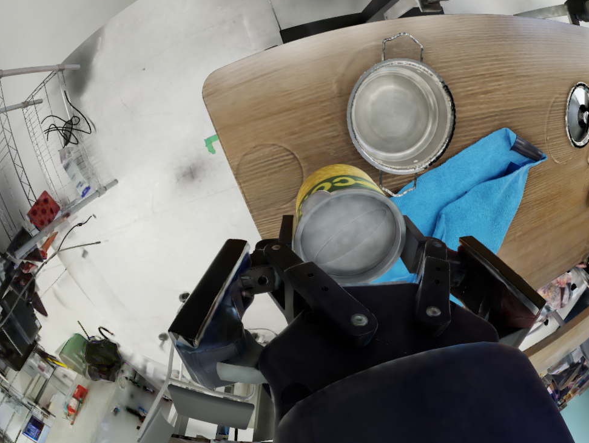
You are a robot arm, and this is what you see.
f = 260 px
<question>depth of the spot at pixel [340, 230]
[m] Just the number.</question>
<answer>0.150</answer>
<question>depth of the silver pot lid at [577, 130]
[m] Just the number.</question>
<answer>0.191</answer>
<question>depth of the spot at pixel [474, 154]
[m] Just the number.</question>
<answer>0.223</answer>
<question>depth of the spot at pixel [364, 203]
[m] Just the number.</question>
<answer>0.142</answer>
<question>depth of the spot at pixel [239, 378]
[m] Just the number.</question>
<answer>0.073</answer>
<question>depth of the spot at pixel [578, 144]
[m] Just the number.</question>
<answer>0.199</answer>
